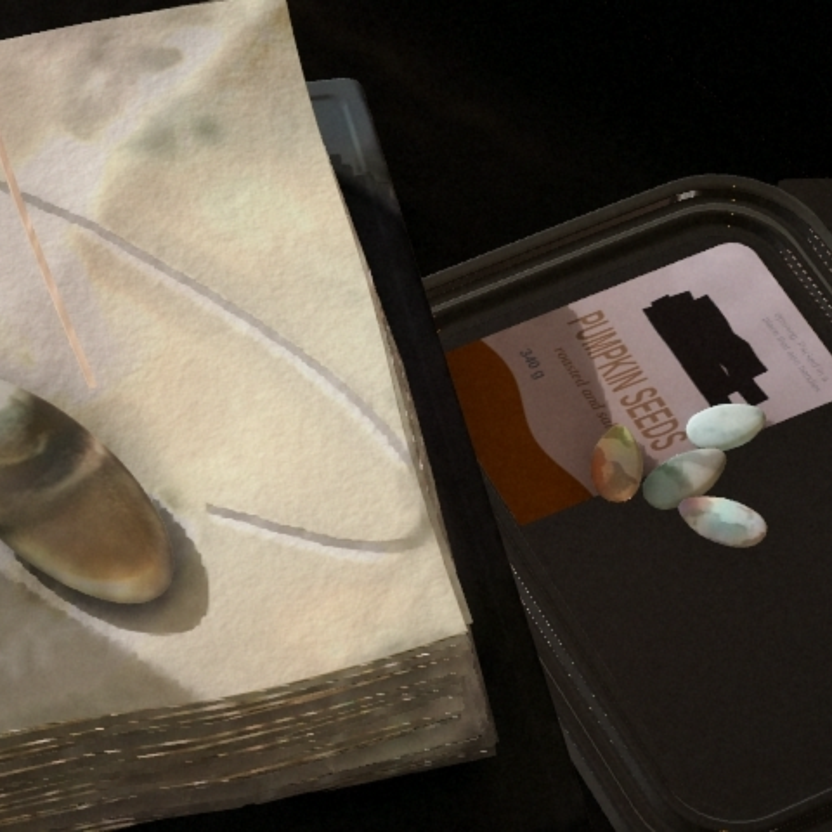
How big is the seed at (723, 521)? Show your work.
Real size ≈ 2.1 cm
Endpoints: (677, 506), (765, 535)
Size in pixels = √((765 − 677)² + (535 − 506)²) = 93 px
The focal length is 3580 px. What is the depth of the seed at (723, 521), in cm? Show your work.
Distance = focal length × real size ÷ size in pixels = 3580 × 2.1 ÷ 93 = 80.8 cm
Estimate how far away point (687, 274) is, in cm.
85.6
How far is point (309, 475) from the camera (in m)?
0.717
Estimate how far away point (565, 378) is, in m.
0.835
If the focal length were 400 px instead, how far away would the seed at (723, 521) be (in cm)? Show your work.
Distance = focal length × real size ÷ size in pixels = 400 × 2.1 ÷ 93 = 9.0 cm
